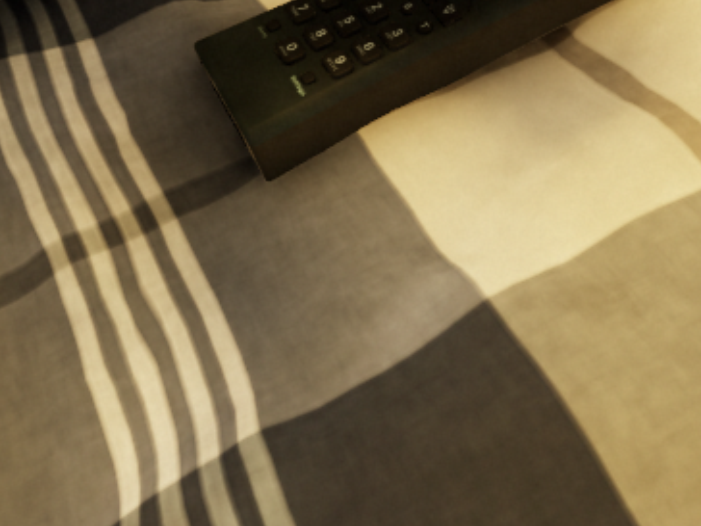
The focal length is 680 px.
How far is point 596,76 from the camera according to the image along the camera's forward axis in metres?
0.206

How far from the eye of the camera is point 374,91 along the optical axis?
198 millimetres

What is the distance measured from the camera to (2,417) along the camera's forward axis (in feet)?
0.610

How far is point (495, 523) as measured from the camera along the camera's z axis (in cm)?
14.2

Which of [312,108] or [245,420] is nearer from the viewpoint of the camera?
[245,420]

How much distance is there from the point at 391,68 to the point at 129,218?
0.291 feet

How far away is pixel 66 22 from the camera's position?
238mm

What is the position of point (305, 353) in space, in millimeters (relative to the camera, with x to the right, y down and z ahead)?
(-11, 23, 177)

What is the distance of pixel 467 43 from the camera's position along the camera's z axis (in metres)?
0.201

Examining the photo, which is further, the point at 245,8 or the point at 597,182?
the point at 245,8

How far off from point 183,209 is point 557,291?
109 mm

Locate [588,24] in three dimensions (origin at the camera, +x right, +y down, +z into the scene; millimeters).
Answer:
(78, -78, 215)

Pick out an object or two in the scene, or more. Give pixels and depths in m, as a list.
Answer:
- remote (472, 6): 0.199 m

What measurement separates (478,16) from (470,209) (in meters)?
0.061

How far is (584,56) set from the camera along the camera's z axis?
211mm

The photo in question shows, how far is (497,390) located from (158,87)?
141mm

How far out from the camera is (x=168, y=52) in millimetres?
223

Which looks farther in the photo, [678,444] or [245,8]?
[245,8]
